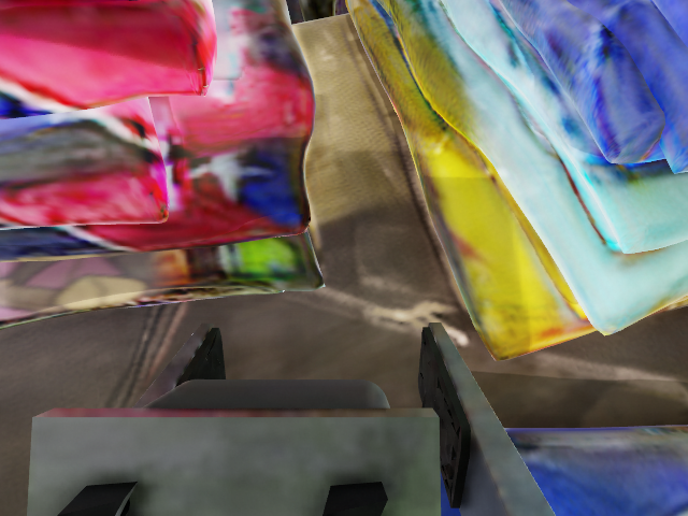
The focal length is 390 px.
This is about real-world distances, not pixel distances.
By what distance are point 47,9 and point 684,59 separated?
130mm

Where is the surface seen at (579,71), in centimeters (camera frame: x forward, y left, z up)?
(10.8, -6.5, 5.2)

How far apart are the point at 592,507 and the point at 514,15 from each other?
15.7 centimetres

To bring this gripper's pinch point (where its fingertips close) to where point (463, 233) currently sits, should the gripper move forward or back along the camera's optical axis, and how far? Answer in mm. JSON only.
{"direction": "forward", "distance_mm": 24}

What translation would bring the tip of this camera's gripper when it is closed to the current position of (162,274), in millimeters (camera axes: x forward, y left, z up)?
(1, 53, 27)

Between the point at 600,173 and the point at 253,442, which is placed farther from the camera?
the point at 600,173

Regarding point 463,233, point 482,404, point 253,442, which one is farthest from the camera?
point 463,233

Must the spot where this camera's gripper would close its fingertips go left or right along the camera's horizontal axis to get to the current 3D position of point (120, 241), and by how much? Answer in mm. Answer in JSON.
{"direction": "left", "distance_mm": 52}

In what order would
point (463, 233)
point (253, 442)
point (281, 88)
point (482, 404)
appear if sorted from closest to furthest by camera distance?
point (253, 442) < point (482, 404) < point (281, 88) < point (463, 233)

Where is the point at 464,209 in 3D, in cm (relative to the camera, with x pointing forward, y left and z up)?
(15.4, -4.8, 1.9)

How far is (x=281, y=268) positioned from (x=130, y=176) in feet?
0.204

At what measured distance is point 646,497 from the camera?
11.7cm

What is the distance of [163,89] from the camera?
0.240ft

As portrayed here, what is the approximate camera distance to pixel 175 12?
0.206 feet

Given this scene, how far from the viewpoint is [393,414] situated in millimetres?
27

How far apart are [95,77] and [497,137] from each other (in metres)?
0.124

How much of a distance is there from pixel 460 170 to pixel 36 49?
0.444 ft

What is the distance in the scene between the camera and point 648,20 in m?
0.098

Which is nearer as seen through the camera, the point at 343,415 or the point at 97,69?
the point at 343,415

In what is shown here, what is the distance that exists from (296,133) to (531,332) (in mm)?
105

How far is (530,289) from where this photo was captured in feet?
0.472

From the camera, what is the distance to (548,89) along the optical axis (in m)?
0.129

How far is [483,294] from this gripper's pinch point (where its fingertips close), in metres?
0.065

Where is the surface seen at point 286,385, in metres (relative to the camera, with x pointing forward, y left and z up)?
(0.040, 0.006, -0.013)

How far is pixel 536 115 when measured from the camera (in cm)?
14.4

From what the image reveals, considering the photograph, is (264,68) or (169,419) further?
(264,68)

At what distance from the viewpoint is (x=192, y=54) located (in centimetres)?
6.6
